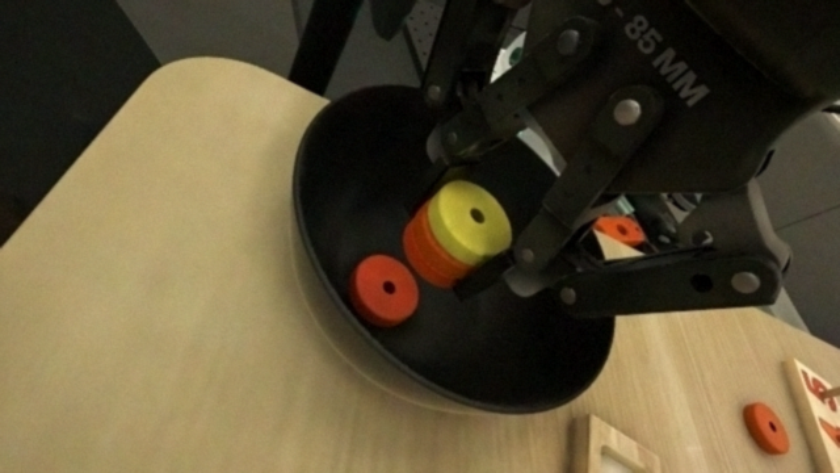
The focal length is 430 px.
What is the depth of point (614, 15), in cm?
11.3
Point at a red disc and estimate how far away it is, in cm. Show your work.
Position in the image: (373, 293)
Endpoints: (358, 266), (408, 316)
Size in pixels = √((408 - 358)² + (316 - 266)²) = 71 px
True size ≈ 3.5 cm
Distance = focal length · true size / size in pixels = 430 · 3.5 / 71 = 21.2 cm
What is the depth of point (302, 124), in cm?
26.6
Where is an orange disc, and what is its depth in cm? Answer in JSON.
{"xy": [778, 444], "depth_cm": 32.0}
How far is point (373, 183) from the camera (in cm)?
25.3
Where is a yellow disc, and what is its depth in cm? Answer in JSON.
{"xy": [453, 218], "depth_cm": 16.4}
